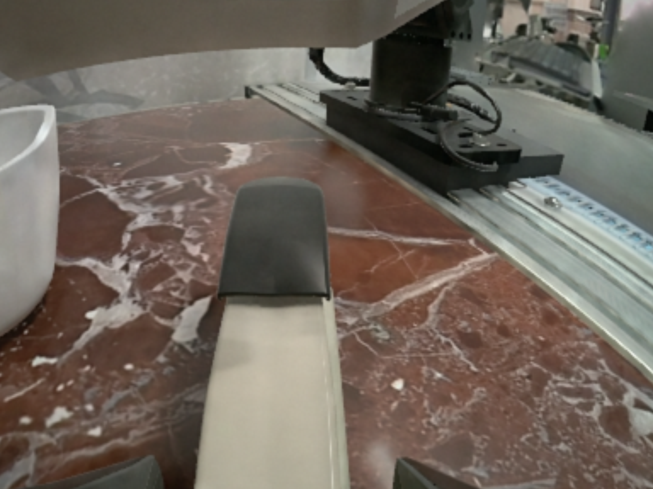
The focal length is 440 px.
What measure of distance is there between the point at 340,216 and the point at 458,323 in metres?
0.096

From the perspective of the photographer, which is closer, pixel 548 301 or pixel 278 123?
pixel 548 301

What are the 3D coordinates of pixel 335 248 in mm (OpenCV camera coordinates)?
(4, 2, 205)

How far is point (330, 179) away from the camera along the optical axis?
0.282 m

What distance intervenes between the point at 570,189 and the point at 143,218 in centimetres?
29.6

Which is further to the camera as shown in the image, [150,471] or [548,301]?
[548,301]

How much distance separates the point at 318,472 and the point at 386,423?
60 millimetres

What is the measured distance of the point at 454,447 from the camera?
11.2 centimetres

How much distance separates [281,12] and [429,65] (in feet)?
1.022

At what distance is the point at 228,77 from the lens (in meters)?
0.566

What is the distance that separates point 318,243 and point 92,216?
176mm

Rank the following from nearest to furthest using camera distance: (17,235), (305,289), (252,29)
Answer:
1. (252,29)
2. (305,289)
3. (17,235)

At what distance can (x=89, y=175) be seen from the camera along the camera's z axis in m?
0.281

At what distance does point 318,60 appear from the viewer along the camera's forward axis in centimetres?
38.5

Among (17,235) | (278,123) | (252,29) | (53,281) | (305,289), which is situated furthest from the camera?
(278,123)

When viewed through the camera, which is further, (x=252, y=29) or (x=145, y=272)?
(x=145, y=272)

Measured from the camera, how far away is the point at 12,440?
9.8cm

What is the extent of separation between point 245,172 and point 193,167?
0.133 ft

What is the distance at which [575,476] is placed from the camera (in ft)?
0.331

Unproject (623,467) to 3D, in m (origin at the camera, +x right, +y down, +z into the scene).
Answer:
(0.094, 0.067, 0.101)

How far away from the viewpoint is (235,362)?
8.2cm

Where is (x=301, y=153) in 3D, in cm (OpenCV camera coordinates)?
(-1.8, -6.9, 32.5)

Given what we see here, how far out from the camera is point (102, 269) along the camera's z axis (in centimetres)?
18.0
